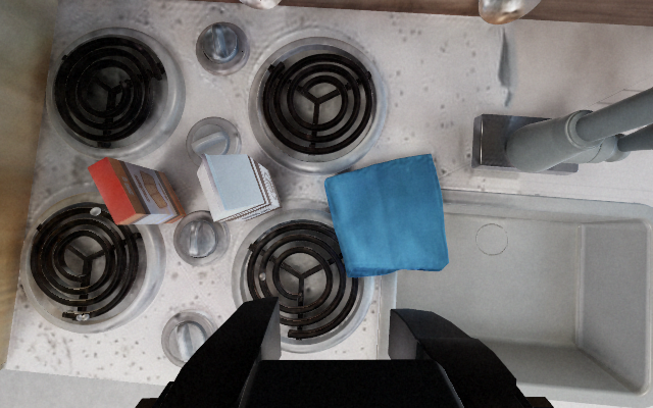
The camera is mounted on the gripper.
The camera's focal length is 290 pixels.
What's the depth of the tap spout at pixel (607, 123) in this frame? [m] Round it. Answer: Approx. 0.18 meters.
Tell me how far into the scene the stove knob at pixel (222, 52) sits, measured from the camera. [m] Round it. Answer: Approx. 0.27 meters.
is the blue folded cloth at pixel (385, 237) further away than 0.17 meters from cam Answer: Yes.
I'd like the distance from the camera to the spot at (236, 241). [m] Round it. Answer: Approx. 0.28 meters.
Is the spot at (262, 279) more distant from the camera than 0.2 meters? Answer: Yes.
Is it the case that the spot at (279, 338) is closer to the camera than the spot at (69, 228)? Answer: Yes.
